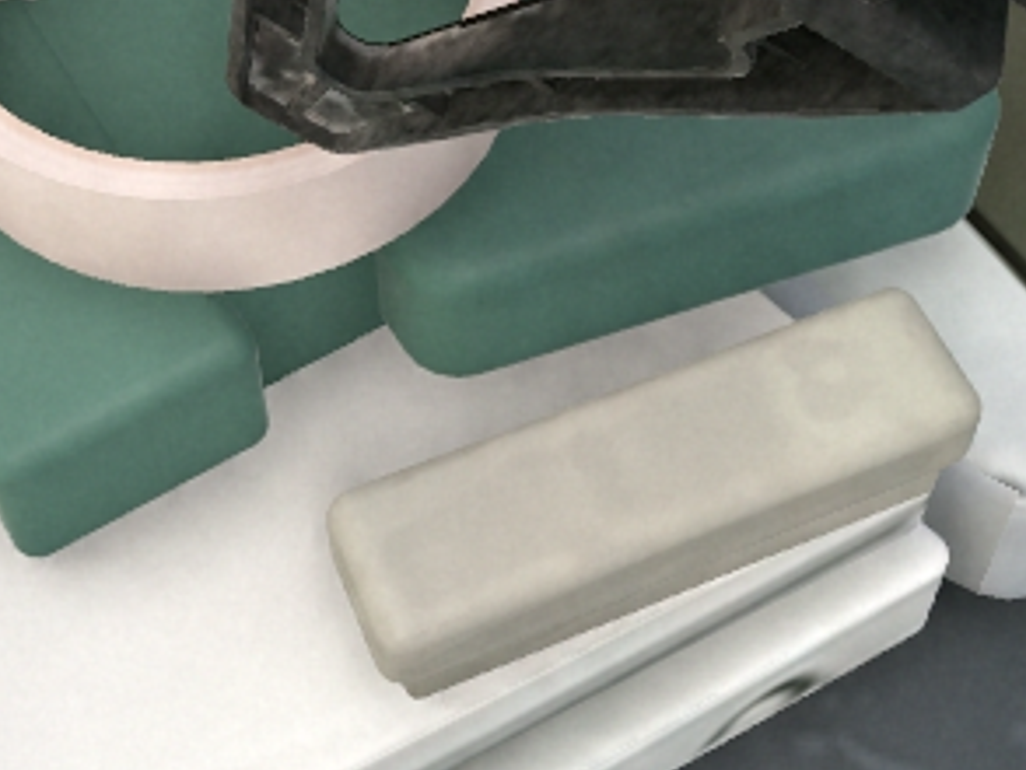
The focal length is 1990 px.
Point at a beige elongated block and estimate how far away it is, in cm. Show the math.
Location: (502, 593)
Edge pixels: (350, 607), (959, 364)
Size in the image = sqrt((959 - 350)^2 + (607 - 364)^2) = 656 px
Real size: about 8.7 cm
Depth = focal length * real size / size in the image = 1990 * 8.7 / 656 = 26.4 cm
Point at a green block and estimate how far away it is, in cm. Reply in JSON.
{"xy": [548, 243], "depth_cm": 28.2}
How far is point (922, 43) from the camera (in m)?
0.143
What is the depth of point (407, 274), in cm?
28.1
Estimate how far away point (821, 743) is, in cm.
31.0
